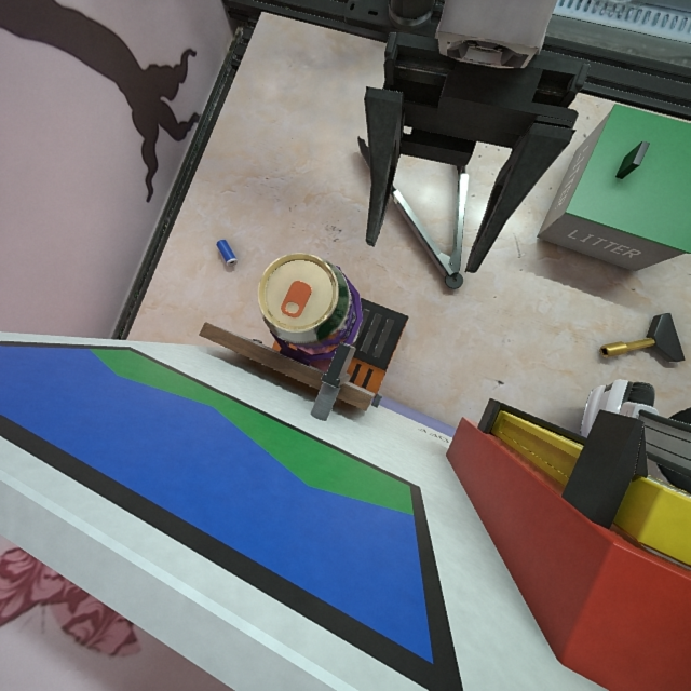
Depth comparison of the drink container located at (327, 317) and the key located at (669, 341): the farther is the key.
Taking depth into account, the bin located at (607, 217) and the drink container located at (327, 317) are 355mm apart.
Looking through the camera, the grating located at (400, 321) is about 365mm away.
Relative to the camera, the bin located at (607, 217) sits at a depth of 335mm.
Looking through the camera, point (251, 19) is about 514mm away.
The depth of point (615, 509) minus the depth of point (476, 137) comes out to -110mm.
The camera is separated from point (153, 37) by 437mm.
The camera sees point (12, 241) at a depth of 382mm.
